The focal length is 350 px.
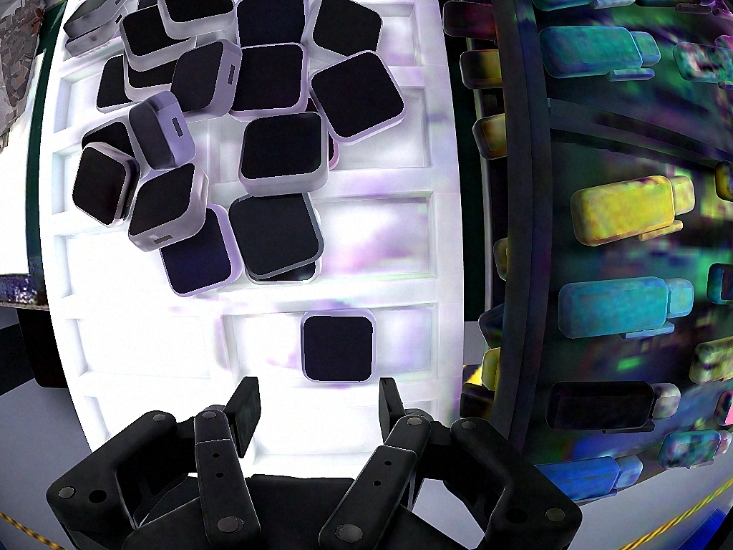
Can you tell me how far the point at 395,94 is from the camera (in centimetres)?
17.5

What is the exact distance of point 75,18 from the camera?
0.469ft

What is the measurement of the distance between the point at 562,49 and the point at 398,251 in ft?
0.496

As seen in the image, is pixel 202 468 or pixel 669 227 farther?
pixel 669 227

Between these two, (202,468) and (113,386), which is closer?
(202,468)

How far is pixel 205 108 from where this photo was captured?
15.9 cm

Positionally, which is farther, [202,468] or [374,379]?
[374,379]

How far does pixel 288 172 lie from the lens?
0.164 meters

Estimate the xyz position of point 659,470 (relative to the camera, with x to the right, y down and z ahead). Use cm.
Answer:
(22.2, 14.8, 16.5)

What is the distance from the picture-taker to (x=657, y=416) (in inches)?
4.89

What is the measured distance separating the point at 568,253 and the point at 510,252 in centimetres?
3.2

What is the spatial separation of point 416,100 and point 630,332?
0.185 m

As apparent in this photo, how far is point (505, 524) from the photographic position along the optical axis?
0.200 ft

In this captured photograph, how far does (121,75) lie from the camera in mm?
178

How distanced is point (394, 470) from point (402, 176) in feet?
0.523

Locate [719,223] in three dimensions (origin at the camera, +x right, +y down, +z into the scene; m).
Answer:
(0.258, -0.038, 0.157)

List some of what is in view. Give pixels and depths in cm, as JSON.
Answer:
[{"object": "rounded square block", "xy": [274, 248], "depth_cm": 18.5}]

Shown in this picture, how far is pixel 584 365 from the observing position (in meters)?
0.167
